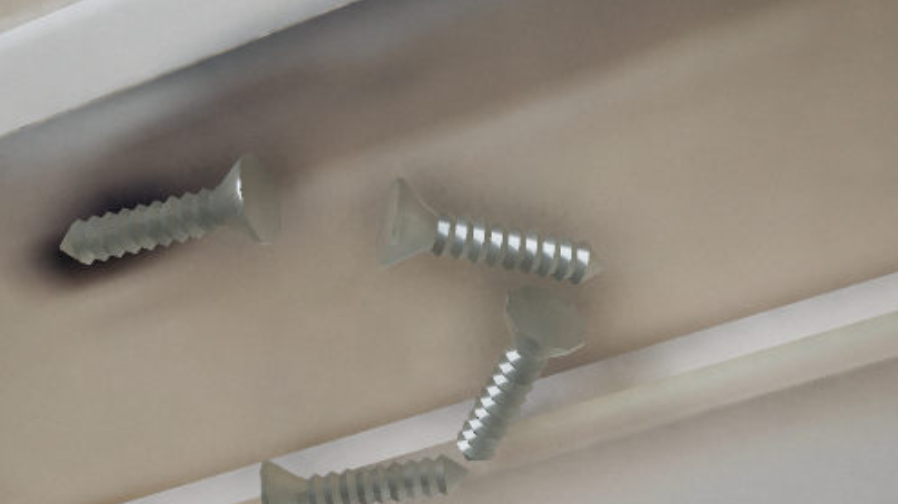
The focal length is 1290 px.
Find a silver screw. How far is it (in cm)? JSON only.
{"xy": [282, 484], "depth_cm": 11.9}
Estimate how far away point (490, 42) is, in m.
0.104
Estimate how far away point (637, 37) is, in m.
0.103
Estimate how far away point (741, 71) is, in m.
0.104
